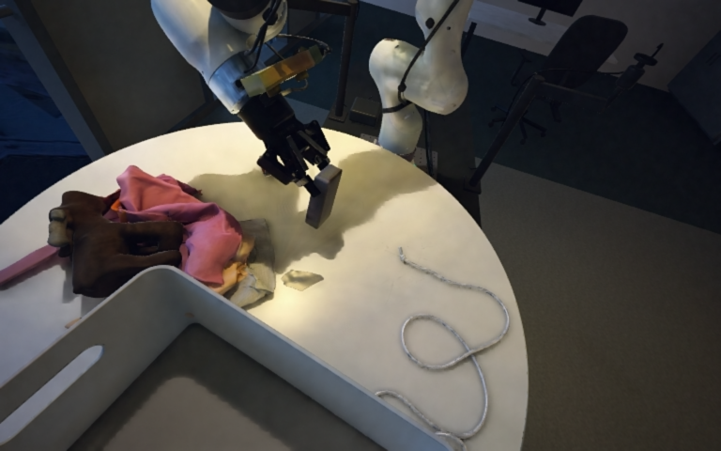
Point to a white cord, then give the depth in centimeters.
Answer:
(447,434), 40.3 centimeters

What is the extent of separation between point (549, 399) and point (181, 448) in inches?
70.44

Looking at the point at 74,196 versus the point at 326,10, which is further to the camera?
the point at 326,10

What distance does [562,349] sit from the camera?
68.59 inches

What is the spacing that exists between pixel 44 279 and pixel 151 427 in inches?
11.55

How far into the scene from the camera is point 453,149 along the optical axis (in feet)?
4.014

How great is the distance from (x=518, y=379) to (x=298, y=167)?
49.1cm

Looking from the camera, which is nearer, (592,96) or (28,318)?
(28,318)

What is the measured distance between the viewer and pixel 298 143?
496 mm

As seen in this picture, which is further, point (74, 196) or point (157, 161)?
point (157, 161)

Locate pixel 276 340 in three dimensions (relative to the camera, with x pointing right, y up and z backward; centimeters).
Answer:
(-9.0, -12.3, -32.3)

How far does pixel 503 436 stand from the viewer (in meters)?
0.434

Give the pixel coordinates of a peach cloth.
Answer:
[239, 261]

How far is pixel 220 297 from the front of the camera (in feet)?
1.078

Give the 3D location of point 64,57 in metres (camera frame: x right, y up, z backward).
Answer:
(-1.413, 0.799, -1.442)

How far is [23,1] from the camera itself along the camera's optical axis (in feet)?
3.977

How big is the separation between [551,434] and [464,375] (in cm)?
144.7

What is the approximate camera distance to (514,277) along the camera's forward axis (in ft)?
6.591

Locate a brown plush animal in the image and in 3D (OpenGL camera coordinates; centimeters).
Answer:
(86, 232), at (-39.3, -1.0, -43.4)

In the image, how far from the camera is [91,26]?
1.512 meters

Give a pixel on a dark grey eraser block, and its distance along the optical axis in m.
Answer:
(329, 181), 0.486 m
